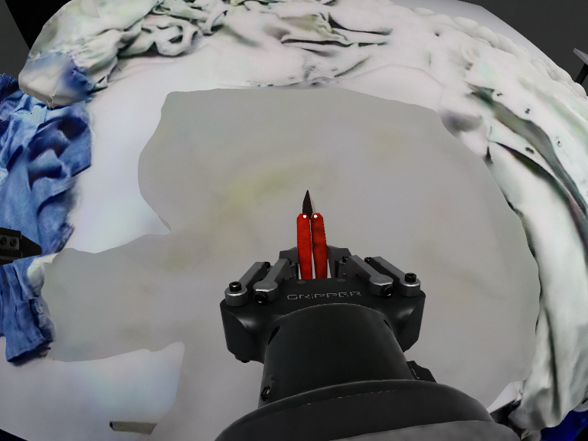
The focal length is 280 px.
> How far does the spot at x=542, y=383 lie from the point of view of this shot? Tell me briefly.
21.1 cm, roughly.
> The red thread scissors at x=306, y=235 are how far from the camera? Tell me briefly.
About 22.7 cm from the camera.
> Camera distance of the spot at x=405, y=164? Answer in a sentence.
I'd estimate 35.8 cm.
